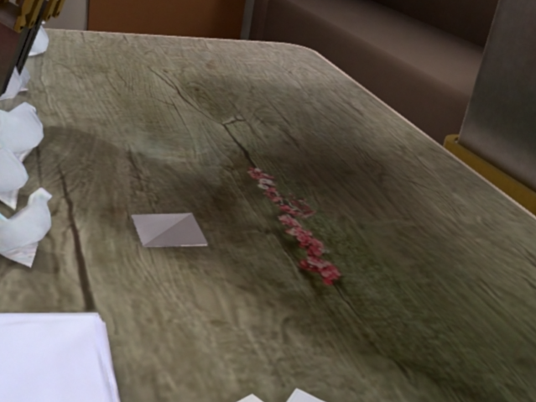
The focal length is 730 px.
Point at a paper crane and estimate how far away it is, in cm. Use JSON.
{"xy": [6, 185], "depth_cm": 51.5}
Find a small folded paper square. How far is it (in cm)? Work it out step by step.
Location: (180, 227)
Endpoints: (136, 230), (200, 229)
Apparent span = √((200 − 136)² + (230 − 229)²) = 64 px
True span ≈ 4.4 cm
Depth = focal length × true span ÷ apparent span = 730 × 4.4 ÷ 64 = 50.2 cm
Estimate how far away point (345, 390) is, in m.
0.362
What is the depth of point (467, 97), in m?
2.118
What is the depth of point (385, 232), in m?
0.526
